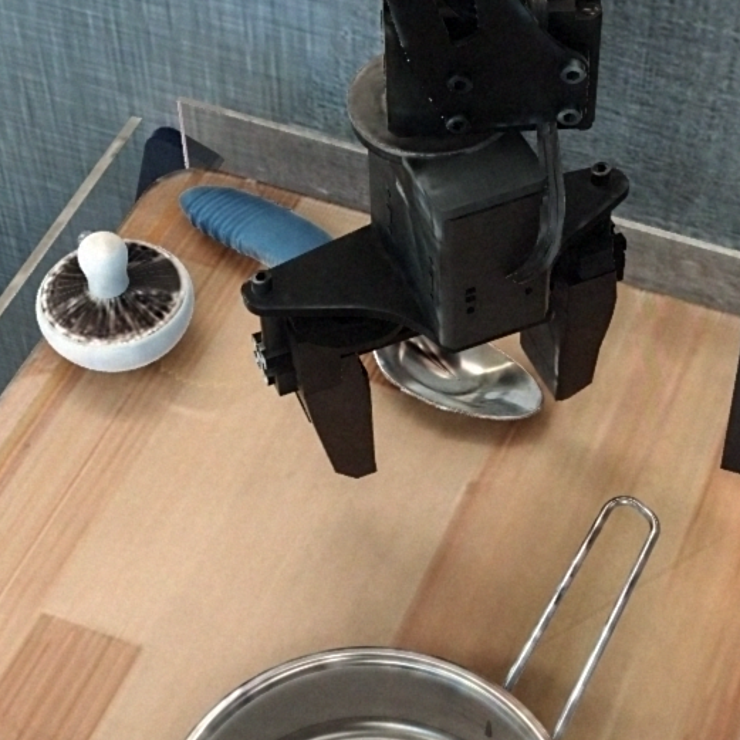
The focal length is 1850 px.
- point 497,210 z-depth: 15.6 inches.
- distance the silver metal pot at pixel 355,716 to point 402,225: 4.9 inches.
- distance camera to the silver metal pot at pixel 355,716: 18.2 inches.
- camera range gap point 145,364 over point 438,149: 5.1 inches.
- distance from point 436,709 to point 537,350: 4.0 inches.
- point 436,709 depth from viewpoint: 17.9 inches.
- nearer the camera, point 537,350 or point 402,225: Point 402,225.
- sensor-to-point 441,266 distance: 16.0 inches.
